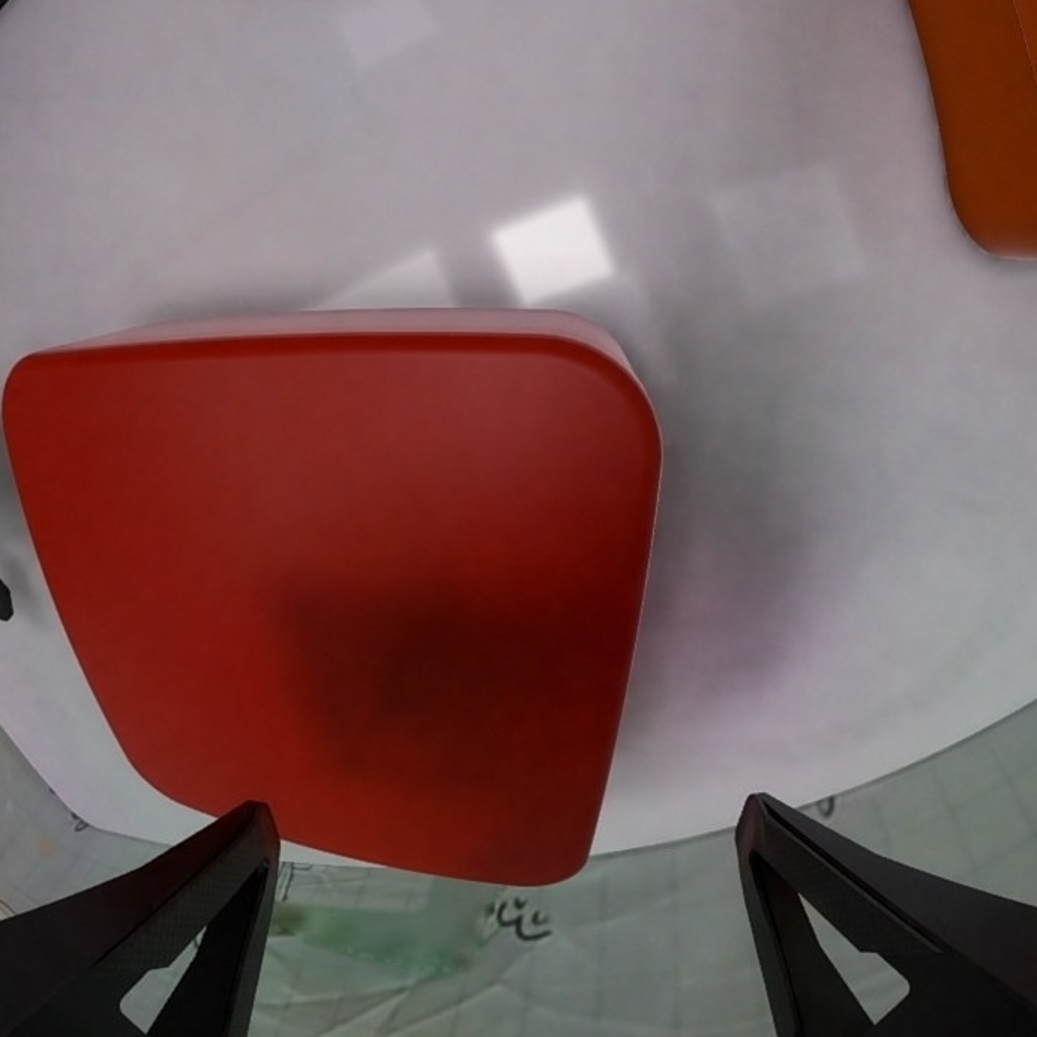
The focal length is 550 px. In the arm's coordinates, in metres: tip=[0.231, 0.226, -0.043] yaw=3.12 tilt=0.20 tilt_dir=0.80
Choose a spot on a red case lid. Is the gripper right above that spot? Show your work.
Red case lid: pixel (450, 589)
Where the gripper would land: (530, 726)
Gap right in the picture ≈ -0.017 m
Gap up in the picture ≈ 0.039 m
Picture right, in the arm's axes = (cos(yaw), sin(yaw)) = (cos(3.12), sin(3.12)) = (-1.000, 0.022)
Picture up, in the arm's axes = (-sin(yaw), cos(yaw)) = (-0.022, -1.000)
Move = gap right × picture right + gap up × picture up = -0.017 × (-1.000, 0.022) + 0.039 × (-0.022, -1.000) = (0.016, -0.039) m
Goal = tip + move = (0.231, 0.226) + (0.016, -0.039) = (0.247, 0.187) m
Distance to move = √(0.016² + (-0.039)²) = 0.042 m
Lined up (within 0.02 m)? 0.042 ≥ 0.02, so no
